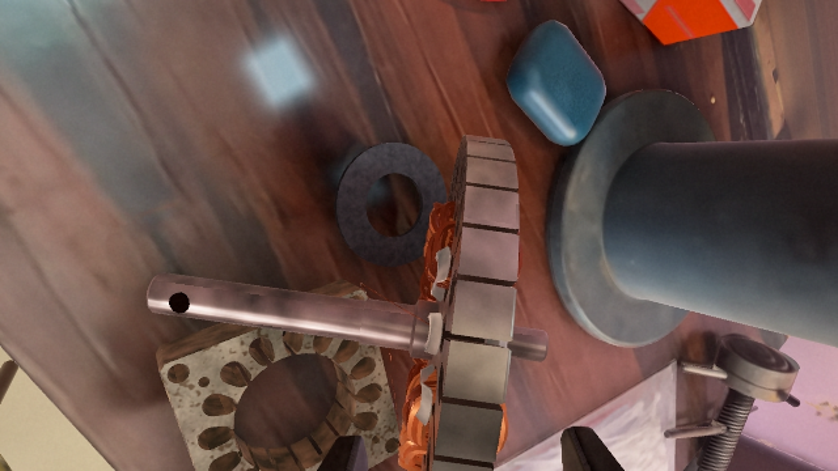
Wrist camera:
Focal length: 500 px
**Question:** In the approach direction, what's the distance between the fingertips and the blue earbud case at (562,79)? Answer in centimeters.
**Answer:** 16.6 centimeters

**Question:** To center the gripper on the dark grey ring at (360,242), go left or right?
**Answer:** Left

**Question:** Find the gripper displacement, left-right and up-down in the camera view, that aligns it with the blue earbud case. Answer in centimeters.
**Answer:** Right: 5.2 centimeters, then up: 3.0 centimeters

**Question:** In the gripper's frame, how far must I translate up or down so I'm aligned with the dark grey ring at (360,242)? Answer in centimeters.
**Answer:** Down: 2.2 centimeters

